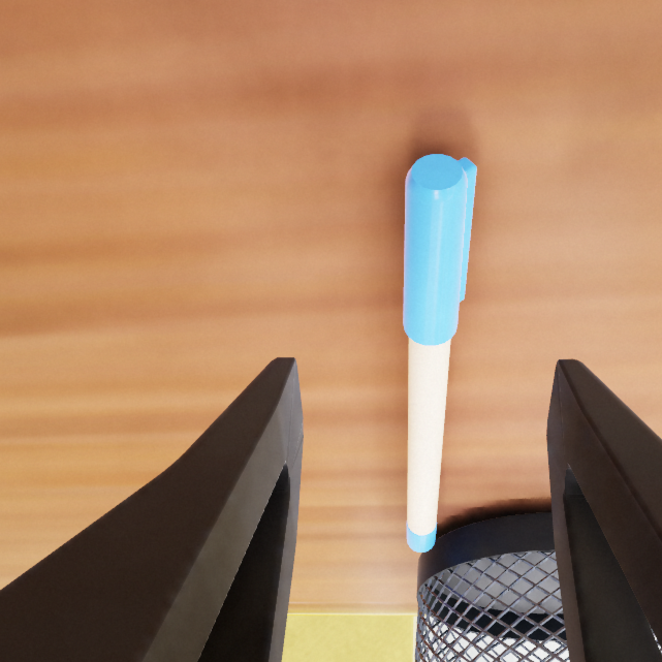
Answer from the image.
1. which is deeper the black mesh pen holder located at (x=514, y=578) or the blue capped pen located at (x=426, y=307)
the black mesh pen holder
2. Along the viewing direction, how far away is point (x=67, y=570)?
6.8 cm
3. Need depth of point (x=462, y=183) from the camera.
12.2 cm
4. What's farther from the viewpoint: point (x=557, y=483) or point (x=231, y=468)?
point (x=557, y=483)
5. i need the depth for point (x=359, y=630)
125.0 cm
6. depth from camera for point (x=217, y=643)
10.1 cm
